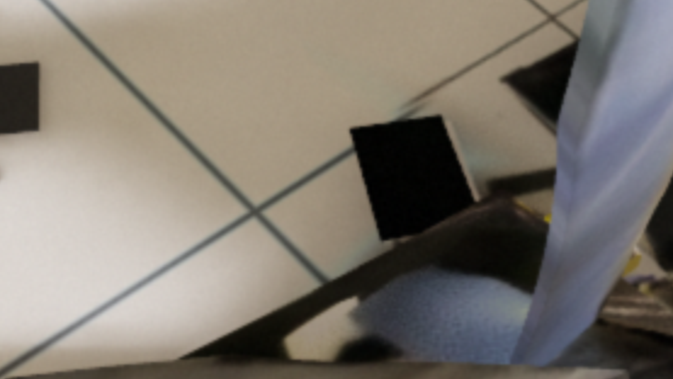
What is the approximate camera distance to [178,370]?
531 mm

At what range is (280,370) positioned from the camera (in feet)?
1.648

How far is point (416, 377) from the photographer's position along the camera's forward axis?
1.508 ft

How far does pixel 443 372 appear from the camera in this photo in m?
0.455
